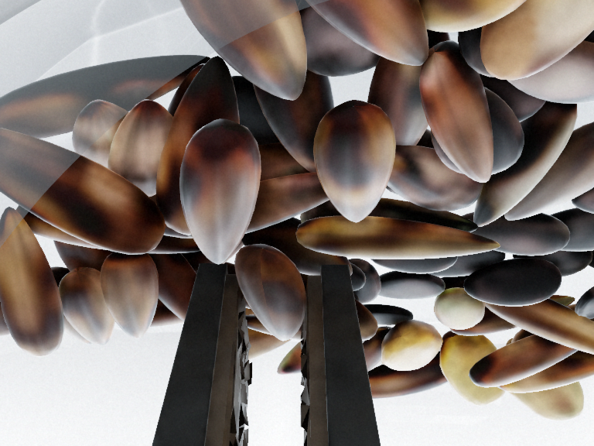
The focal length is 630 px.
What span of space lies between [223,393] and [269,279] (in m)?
0.016

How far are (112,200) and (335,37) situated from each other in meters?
0.027

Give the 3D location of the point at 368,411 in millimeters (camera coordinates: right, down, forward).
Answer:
(8, 22, 74)

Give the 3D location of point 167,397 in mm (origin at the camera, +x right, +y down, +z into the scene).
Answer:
(-15, 21, 75)

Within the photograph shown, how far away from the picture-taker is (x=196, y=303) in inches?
3.42

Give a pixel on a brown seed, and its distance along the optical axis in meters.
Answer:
(264, 289), 0.085 meters

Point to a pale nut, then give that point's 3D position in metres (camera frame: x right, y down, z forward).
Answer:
(467, 310), at (0.030, 0.015, 0.110)

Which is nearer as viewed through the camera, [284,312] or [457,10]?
[457,10]

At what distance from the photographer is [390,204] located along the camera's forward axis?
83 millimetres

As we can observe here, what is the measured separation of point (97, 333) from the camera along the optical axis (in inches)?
4.08

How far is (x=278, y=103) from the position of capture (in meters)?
0.063

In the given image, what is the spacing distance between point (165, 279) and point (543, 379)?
0.072 m

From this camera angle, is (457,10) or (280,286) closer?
(457,10)

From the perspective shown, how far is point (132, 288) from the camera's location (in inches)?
3.69

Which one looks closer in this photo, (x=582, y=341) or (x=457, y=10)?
(x=457, y=10)

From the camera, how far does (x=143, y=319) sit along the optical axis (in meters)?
0.103

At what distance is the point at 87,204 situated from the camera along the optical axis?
6.0 centimetres

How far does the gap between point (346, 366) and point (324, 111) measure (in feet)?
0.106

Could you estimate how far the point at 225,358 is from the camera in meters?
0.080
